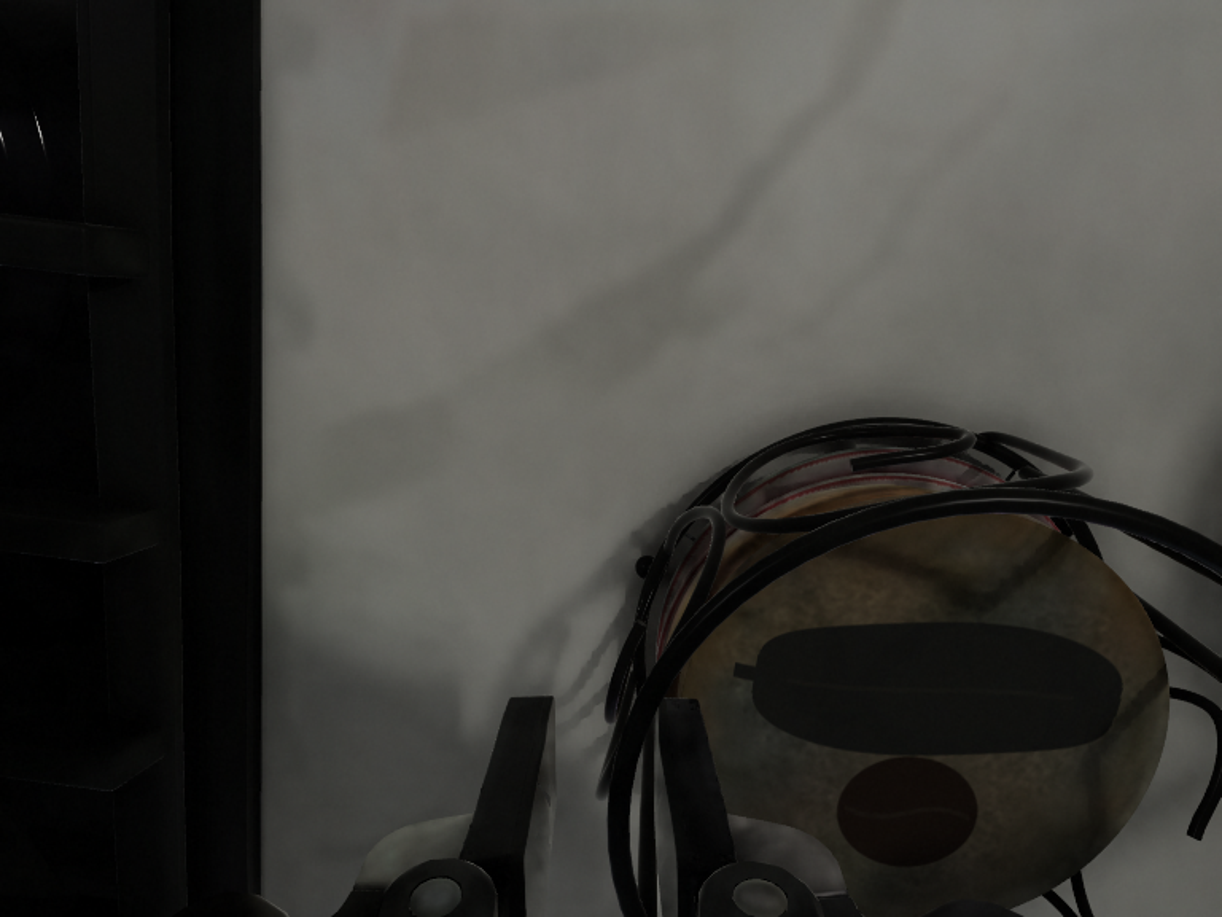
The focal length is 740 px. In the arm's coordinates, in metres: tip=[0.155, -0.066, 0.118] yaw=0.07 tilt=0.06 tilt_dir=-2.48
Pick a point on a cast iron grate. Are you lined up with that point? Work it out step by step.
Cast iron grate: pixel (105, 253)
Going straight down, the gripper lands at: (619, 579)
Gap right in the picture: about -0.103 m
Gap up in the picture: about 0.078 m
Picture right, in the arm's axes = (cos(yaw), sin(yaw)) = (cos(0.07), sin(0.07)) = (0.998, 0.070)
Picture up, in the arm's axes = (-sin(yaw), cos(yaw)) = (-0.070, 0.998)
Move = gap right * picture right + gap up * picture up = -0.103 * (0.998, 0.070) + 0.078 * (-0.070, 0.998) = (-0.108, 0.071) m
New position = tip + move = (0.155, -0.066) + (-0.108, 0.071) = (0.047, 0.005) m
Length of the move = sqrt((-0.108)^2 + 0.071^2) = 0.129 m
Lined up (within 0.02 m)? 0.129 >= 0.02, so no
